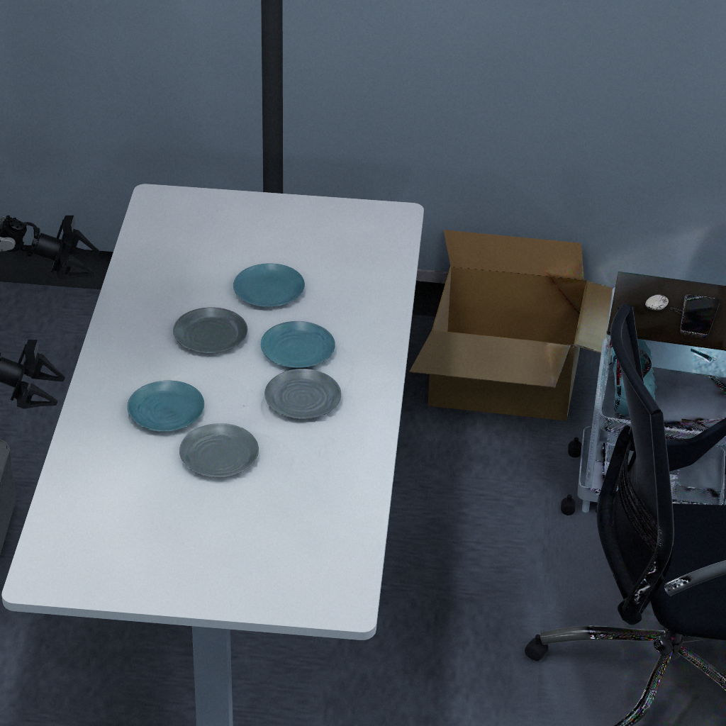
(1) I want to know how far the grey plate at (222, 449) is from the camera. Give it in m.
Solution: Approximately 4.43 m.
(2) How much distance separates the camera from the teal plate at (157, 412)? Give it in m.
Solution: Approximately 4.53 m.
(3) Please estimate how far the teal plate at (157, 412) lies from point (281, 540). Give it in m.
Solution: Approximately 0.52 m.
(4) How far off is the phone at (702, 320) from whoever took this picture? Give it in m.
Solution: Approximately 5.01 m.
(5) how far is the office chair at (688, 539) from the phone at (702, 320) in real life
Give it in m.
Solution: Approximately 0.65 m.
